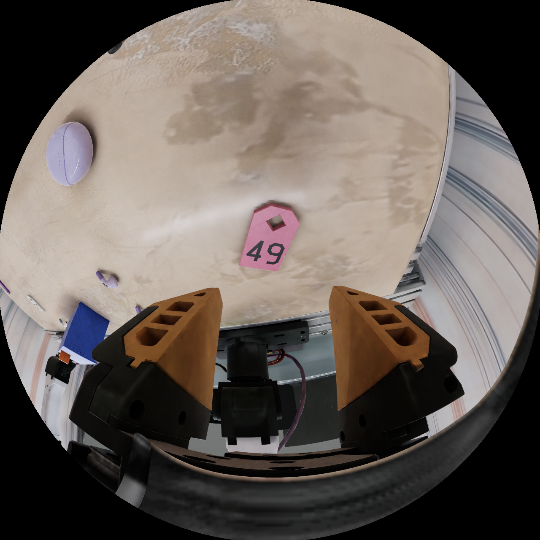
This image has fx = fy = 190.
The z-distance from the camera to the point at (243,294) is 20.6 centimeters.
The camera sees the point at (460,193) at a depth of 13.2 centimeters.
The camera's distance to the pink tag near (255,252) comes out to 15.5 centimeters.
